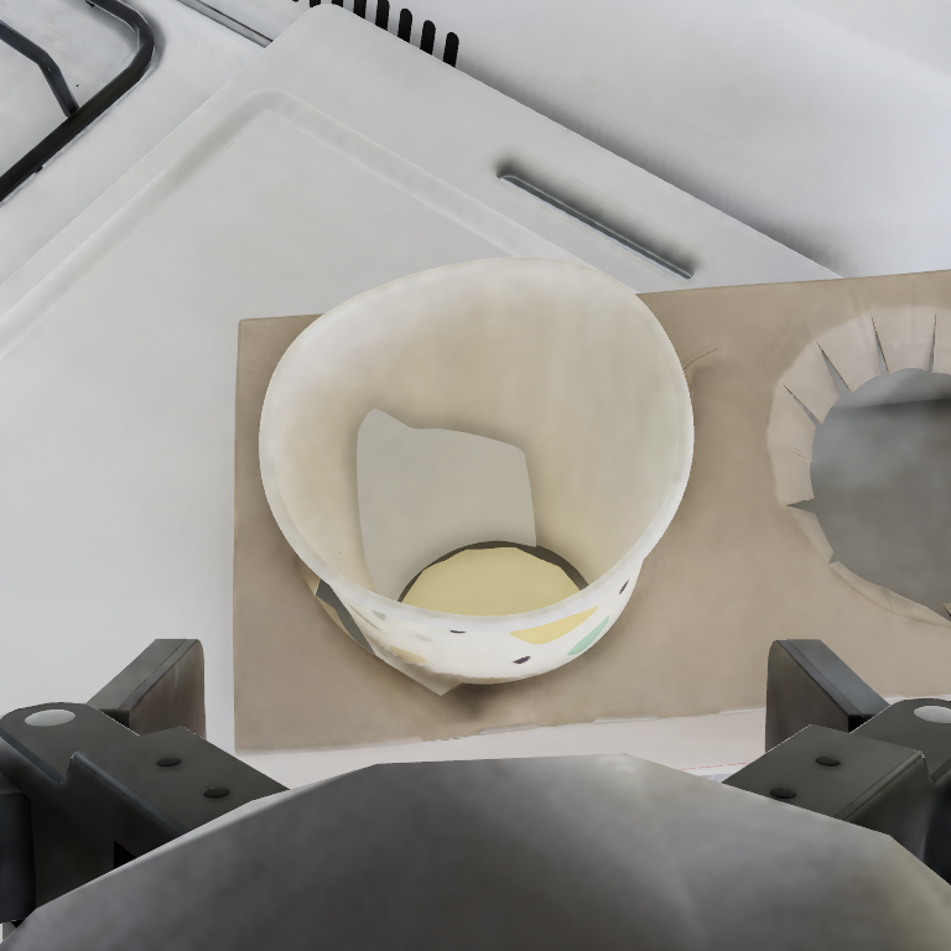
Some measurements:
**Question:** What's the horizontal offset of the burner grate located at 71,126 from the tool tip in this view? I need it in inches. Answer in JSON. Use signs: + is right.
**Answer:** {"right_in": -6.6}

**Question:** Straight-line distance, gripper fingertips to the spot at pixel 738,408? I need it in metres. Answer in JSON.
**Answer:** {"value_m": 0.111}

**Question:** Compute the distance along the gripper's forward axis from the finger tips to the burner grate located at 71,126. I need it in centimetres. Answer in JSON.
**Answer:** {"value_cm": 29.8}

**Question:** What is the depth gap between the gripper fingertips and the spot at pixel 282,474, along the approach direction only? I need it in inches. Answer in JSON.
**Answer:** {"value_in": 1.8}

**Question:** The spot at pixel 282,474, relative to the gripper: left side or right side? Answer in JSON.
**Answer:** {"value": "left"}

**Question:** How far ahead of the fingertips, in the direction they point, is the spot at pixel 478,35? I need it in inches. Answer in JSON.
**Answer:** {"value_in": 10.1}

